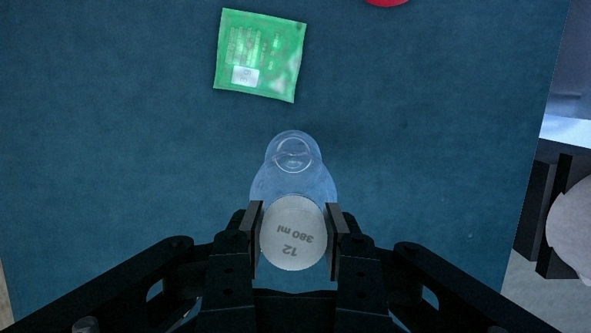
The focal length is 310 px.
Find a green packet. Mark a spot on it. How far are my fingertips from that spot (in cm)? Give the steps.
Where the fingertips would meet: pixel (293, 224), depth: about 15.4 cm
Green packet: pixel (276, 52), depth: about 35.0 cm
Ahead = object depth - fingertip depth = 35.0 - 15.4 = 19.6 cm
Right of the fingertips: about -2.1 cm
Down from the fingertips: about -15.8 cm
Straight-line distance = sqrt(ahead^2 + right^2 + down^2) = sqrt(19.6^2 + (-2.1)^2 + (-15.8)^2) = 25.3 cm
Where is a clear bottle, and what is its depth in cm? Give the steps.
Location: (295, 159)
Opposite edges: (257, 172), (329, 172)
Size in the image = 329 - 257 = 72 px
Real size: about 4.3 cm
Distance = focal length * real size / size in the image = 310 * 4.3 / 72 = 18.5 cm
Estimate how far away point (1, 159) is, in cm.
39.1
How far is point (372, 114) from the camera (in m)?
0.376
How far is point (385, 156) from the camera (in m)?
0.389
